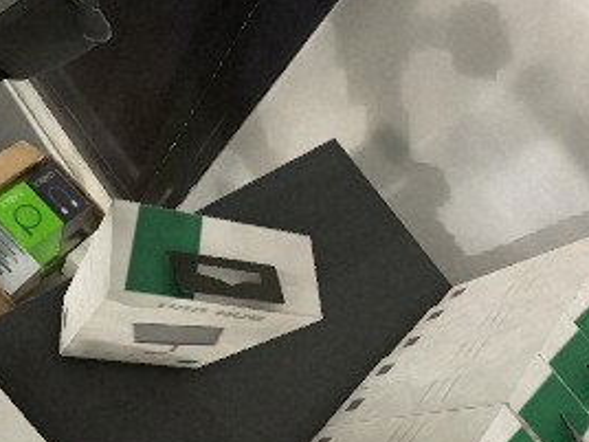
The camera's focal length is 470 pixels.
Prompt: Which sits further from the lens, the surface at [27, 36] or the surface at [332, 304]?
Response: surface at [332, 304]

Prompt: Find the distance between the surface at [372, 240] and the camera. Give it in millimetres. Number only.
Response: 497

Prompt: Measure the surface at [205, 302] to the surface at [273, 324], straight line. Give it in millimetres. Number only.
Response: 47

